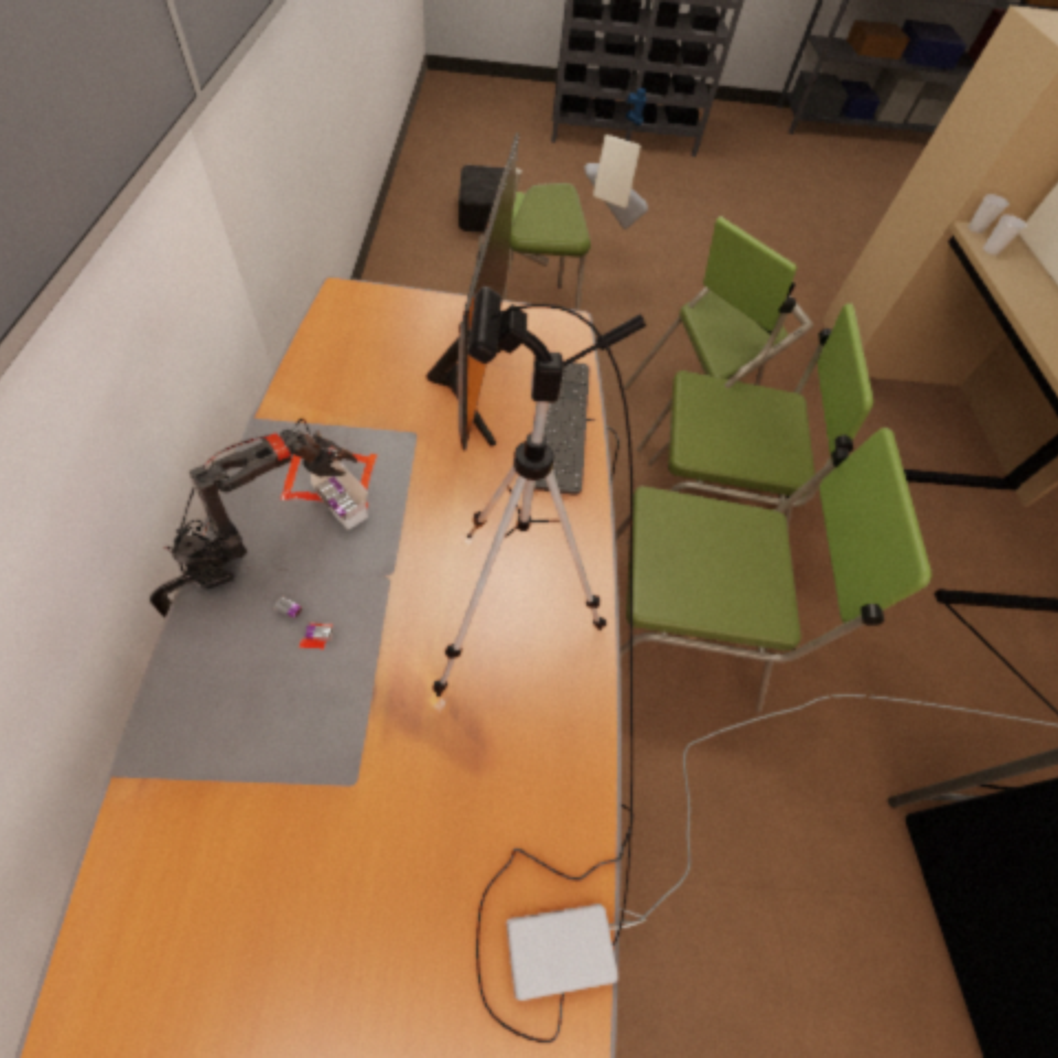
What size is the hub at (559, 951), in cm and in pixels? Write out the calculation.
Physical size ~ 15.0 cm
Edges: (511, 960), (612, 943)
Size in pixels = sqrt((612 - 511)**2 + (960 - 943)**2) = 102 px
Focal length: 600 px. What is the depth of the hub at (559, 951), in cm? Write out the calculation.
Distance = focal length * physical size / size in pixels = 600 * 15.0 / 102 = 88.2 cm
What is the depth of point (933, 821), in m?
1.604
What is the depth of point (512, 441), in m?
1.434
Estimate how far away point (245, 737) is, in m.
1.019
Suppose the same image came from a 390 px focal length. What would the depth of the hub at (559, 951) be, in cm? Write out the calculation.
Distance = focal length * physical size / size in pixels = 390 * 15.0 / 102 = 57.4 cm
